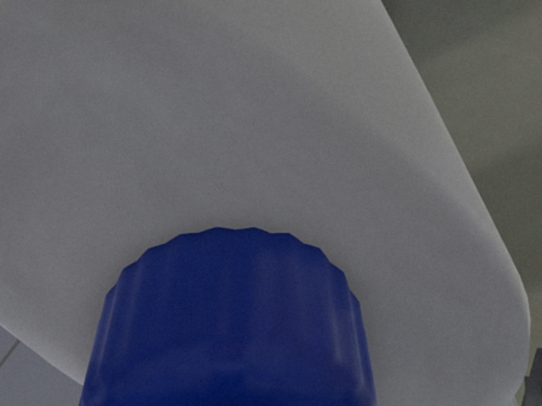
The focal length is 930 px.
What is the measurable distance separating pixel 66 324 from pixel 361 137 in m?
0.042

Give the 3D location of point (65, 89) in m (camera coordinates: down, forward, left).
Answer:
(-0.012, 0.100, 0.022)

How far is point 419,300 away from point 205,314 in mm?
33

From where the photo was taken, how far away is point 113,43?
10.0 centimetres

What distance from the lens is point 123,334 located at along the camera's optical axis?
0.299 ft

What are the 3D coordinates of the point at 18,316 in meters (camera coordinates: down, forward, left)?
(0.014, 0.111, 0.030)

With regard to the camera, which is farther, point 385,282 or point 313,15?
point 313,15

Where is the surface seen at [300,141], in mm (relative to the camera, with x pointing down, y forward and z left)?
(-7, 105, -3)

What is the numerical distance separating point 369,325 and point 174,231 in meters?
0.026

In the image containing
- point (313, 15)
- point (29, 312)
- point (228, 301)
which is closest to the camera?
point (228, 301)

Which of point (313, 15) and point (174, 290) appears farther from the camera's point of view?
point (313, 15)

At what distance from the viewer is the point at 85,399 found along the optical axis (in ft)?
0.296

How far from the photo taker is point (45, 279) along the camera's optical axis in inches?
4.21

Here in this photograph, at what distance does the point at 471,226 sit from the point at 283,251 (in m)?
0.031

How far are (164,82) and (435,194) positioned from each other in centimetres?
3.8

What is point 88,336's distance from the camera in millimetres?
109

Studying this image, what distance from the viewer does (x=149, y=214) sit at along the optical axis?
4.00 inches

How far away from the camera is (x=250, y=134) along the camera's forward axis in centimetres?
10.2

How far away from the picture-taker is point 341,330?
0.094m

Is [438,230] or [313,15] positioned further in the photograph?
[313,15]

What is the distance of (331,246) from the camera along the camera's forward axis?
0.345 ft

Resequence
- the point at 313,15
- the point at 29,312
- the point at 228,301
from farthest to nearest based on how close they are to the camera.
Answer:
the point at 313,15 > the point at 29,312 > the point at 228,301

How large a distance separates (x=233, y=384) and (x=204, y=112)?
0.031 m
